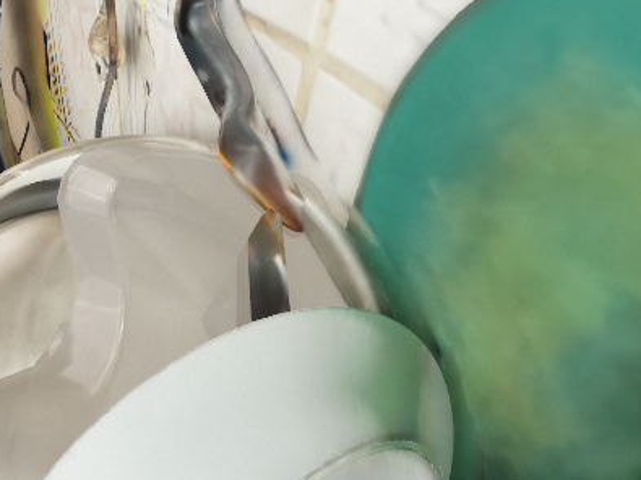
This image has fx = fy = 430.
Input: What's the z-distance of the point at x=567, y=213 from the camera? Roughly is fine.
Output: 5 inches or so.
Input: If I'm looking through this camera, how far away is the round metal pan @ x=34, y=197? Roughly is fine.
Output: I'd estimate 8 inches.
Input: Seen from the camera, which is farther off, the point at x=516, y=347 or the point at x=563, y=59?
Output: The point at x=516, y=347 sits farther back.
